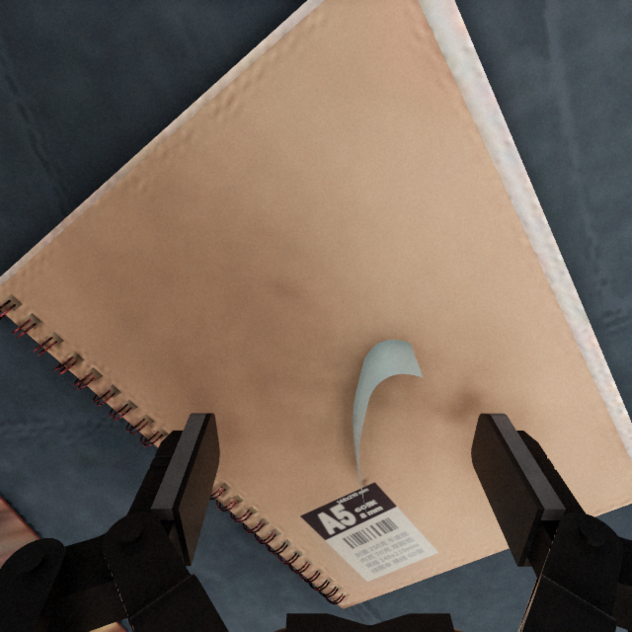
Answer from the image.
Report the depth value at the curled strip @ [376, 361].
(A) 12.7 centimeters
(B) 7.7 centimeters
(A)
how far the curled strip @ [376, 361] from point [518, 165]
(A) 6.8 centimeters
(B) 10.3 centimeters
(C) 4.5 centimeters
(A)
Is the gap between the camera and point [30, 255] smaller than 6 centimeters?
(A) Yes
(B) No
(B)
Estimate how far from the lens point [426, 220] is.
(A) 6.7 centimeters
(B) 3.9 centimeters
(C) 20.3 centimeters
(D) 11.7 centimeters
(D)
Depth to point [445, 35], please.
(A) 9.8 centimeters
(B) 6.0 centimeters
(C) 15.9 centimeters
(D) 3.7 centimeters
(A)
